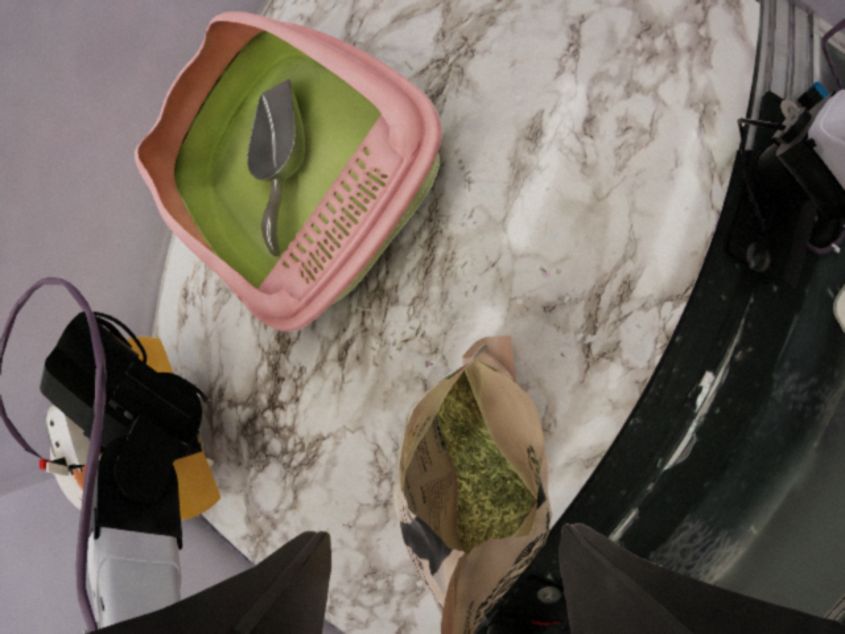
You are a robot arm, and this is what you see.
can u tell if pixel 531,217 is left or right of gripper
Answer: right
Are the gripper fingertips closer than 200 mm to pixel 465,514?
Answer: No
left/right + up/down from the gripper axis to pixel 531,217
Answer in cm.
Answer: right 10.1 and up 20.7
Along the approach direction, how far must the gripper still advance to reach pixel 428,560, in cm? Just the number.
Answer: 10.6
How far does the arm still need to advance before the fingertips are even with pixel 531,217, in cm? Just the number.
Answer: 23.8
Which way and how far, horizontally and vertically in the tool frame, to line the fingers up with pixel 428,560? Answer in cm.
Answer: left 0.2 and down 4.9
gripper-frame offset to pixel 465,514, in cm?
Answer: right 3.7, down 8.4 and forward 27.1
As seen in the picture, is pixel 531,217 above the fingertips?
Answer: Yes
